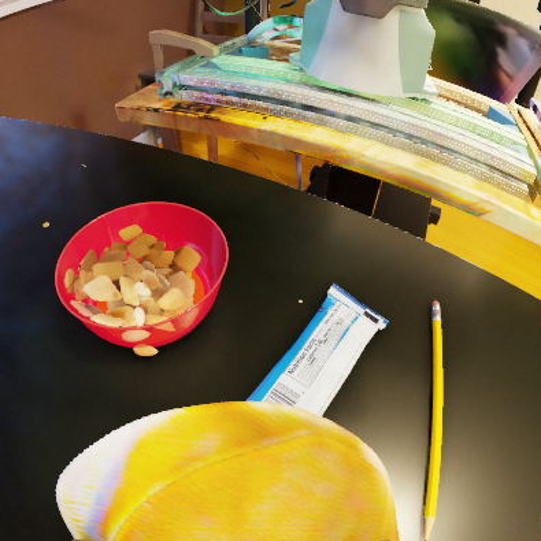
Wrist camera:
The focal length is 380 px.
Compute the depth of point (397, 236) in camera coordinates. No need to be exact. Tell me briefly.
Depth: 35 cm.
Not the pixel distance, the real one: how far is the yellow pencil seen at (436, 415) from the blue white packet seen at (310, 374)? No need to be exact. Tell me briefly.
Close to 9 cm.
Point (345, 310) and the yellow pencil seen at (436, 415): which one is nearer to the camera? Reply in plain English.
The yellow pencil seen at (436, 415), by the look of it.
What's the z-distance of the blue white packet seen at (310, 374) from the camera? No need to be exact. Answer in a sentence.
The depth is 22 cm.
Guess how far point (39, 232) is from the lens. No need to be exact. Answer in a sentence.
I'd say 32 cm.
farther from camera: point (122, 192) or point (440, 440)? Answer in a sentence.
Point (122, 192), it's more distant.
Which is closer to the camera if you compare point (237, 391) and point (291, 212)? Answer in a sentence.
Point (237, 391) is in front.
What is the Euclidean distance between point (291, 212) and point (122, 192)? No need to be exact. Answer in a sentence.
My estimate is 18 cm.
